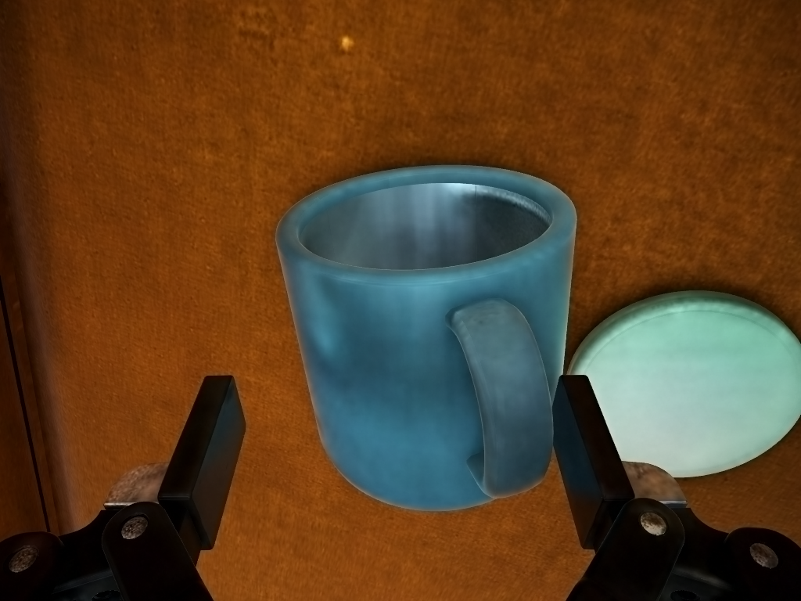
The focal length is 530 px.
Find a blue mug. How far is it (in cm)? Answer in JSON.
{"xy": [447, 273], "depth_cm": 11.5}
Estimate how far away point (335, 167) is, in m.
0.19
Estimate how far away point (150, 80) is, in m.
0.19
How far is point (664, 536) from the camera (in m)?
0.10
